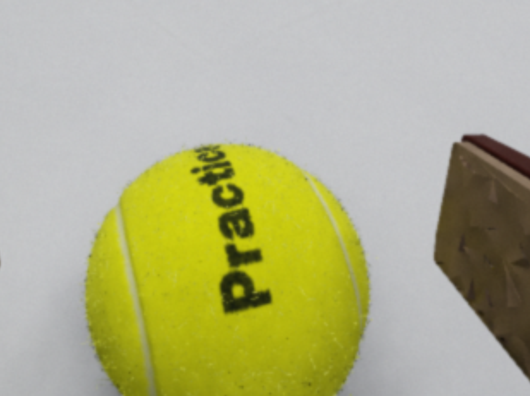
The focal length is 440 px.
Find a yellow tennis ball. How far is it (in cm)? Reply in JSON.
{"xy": [252, 264], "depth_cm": 7.6}
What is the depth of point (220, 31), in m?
0.26
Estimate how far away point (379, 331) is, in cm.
13.2
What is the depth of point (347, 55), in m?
0.24
